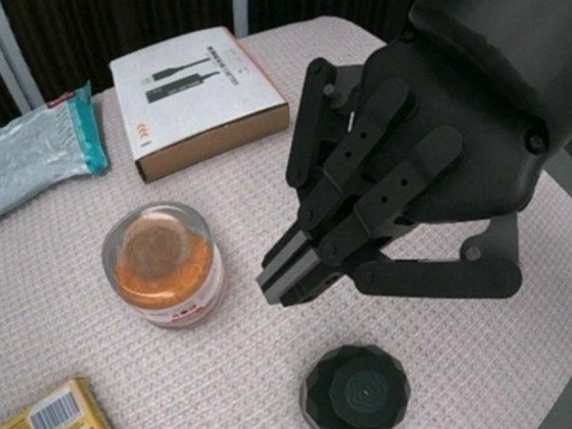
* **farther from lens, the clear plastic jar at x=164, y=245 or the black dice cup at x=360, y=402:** the clear plastic jar
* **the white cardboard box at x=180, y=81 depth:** 0.37 m
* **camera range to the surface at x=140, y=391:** 0.23 m
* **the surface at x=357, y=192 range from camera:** 0.13 m
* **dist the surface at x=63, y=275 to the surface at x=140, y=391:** 0.14 m
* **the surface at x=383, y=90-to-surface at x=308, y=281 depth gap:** 0.03 m
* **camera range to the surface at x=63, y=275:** 0.28 m
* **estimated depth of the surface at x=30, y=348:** 0.24 m
